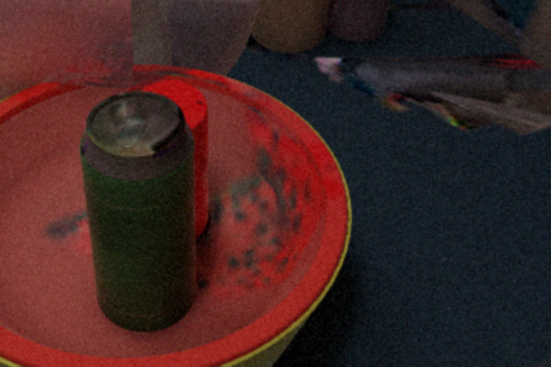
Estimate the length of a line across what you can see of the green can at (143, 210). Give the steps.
Physical span ≈ 5.2 cm
Endpoints: (86, 214), (195, 208)
Span in the image = √((195 − 86)² + (214 − 208)²) = 109 px
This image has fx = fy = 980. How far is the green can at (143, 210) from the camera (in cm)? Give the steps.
Distance = focal length × physical span ÷ span in the image = 980 × 5.2 ÷ 109 = 46.8 cm
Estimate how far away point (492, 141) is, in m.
0.70
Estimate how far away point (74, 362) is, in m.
0.45
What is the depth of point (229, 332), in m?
0.50
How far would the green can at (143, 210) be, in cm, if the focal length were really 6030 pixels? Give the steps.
Distance = focal length × physical span ÷ span in the image = 6030 × 5.2 ÷ 109 = 287.7 cm
